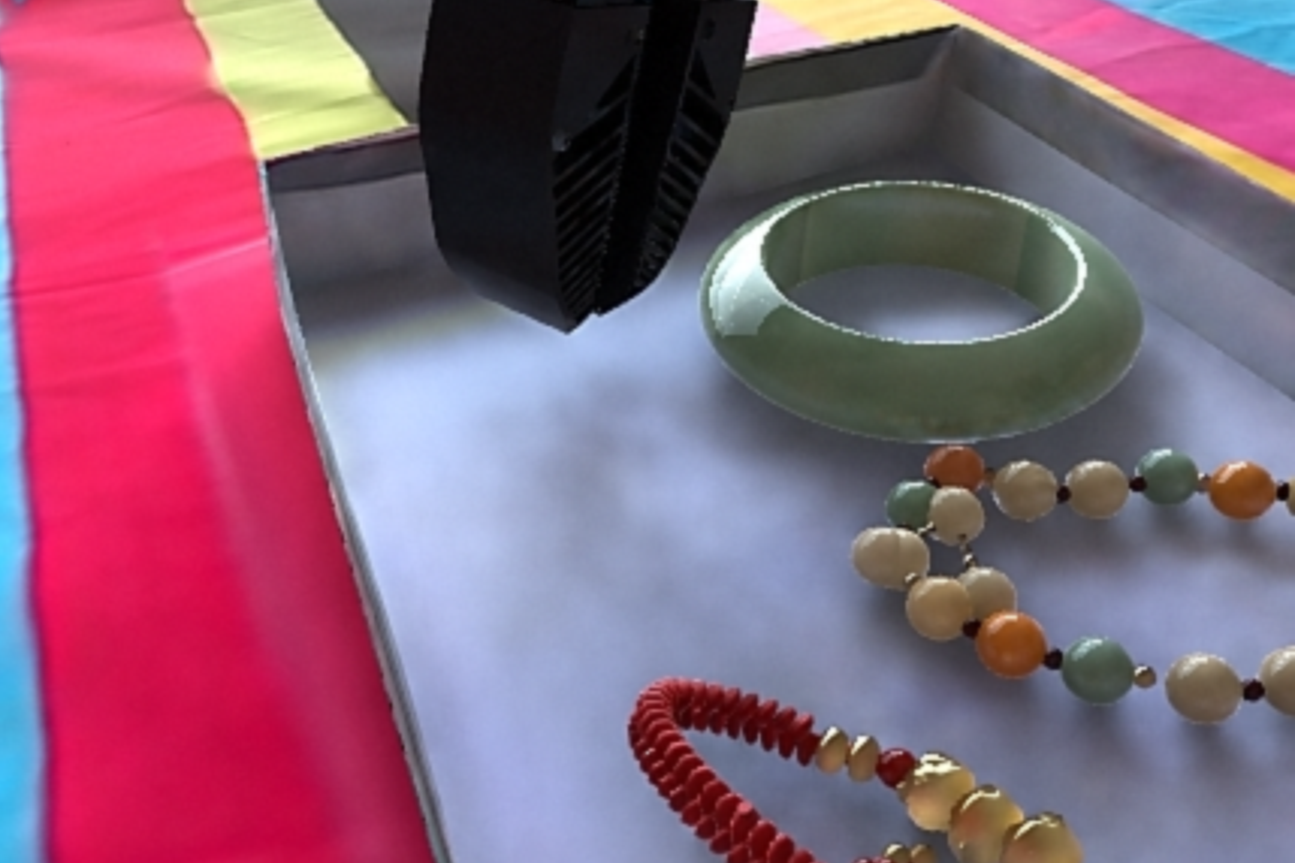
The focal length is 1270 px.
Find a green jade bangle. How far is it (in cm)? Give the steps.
Position in the image: (873, 372)
Edge pixels: (701, 312), (1143, 312)
Size in the image = 1143 - 701 = 442 px
Actual size ≈ 8.1 cm
Depth = focal length · actual size / size in the image = 1270 · 8.1 / 442 = 23.3 cm
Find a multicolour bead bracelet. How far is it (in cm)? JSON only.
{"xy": [946, 487], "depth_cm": 20.7}
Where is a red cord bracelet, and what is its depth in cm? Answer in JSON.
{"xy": [988, 843], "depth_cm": 15.8}
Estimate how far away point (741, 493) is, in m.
0.226
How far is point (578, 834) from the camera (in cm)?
17.3
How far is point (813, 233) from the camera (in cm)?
27.1
